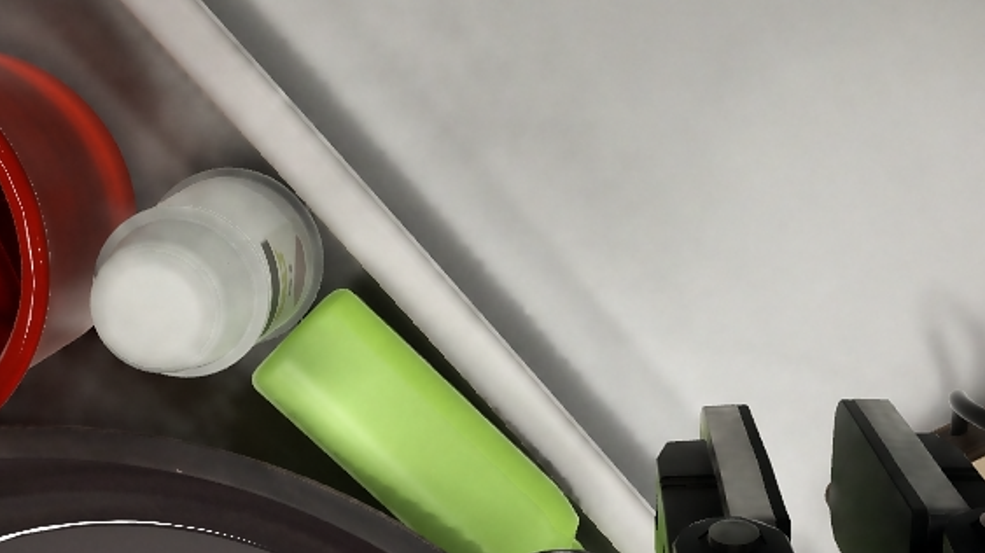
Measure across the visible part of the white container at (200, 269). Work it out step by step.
Real size ~ 3.6 cm
Endpoints: (155, 206), (253, 344)
Apparent size = sqrt((253 - 155)**2 + (344 - 206)**2) = 169 px
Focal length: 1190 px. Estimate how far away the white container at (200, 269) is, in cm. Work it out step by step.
Distance = focal length * real size / apparent size = 1190 * 3.6 / 169 = 25.3 cm
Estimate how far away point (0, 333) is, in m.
0.296
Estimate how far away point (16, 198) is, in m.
0.230
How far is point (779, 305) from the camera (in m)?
0.322
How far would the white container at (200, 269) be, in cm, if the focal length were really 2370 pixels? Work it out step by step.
Distance = focal length * real size / apparent size = 2370 * 3.6 / 169 = 50.5 cm
